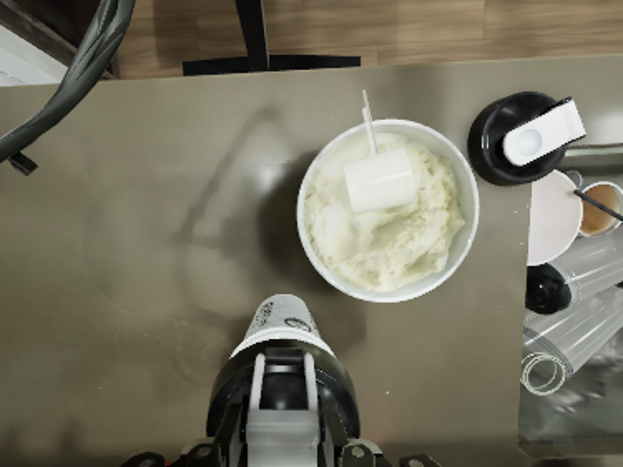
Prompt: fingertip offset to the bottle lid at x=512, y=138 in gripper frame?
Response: right: 21.7cm, then up: 20.4cm, then forward: 8.8cm

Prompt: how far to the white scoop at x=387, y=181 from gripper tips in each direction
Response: right: 7.9cm, then up: 14.6cm, then forward: 4.2cm

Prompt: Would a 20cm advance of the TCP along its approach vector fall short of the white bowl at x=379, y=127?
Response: no

